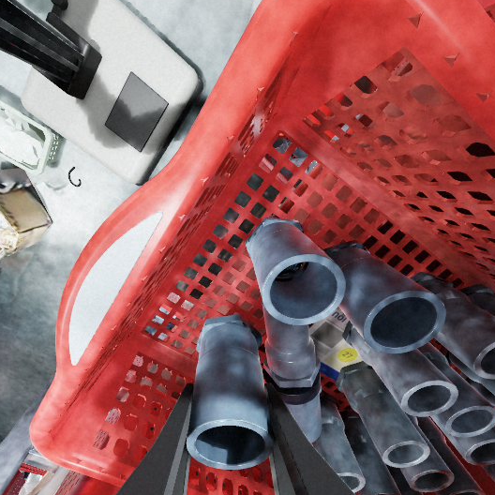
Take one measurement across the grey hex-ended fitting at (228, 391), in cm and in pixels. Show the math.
Physical size ≈ 3.1 cm
Edge pixels: (193, 391), (265, 391)
Apparent size = 265 − 193 = 72 px
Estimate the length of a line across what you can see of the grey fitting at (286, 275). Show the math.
Physical size ≈ 3.2 cm
Edge pixels: (262, 298), (318, 247)
Apparent size = √((318 − 262)² + (298 − 247)²) = 76 px
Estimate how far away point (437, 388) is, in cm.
12.3
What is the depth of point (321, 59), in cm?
6.7
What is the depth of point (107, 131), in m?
0.834
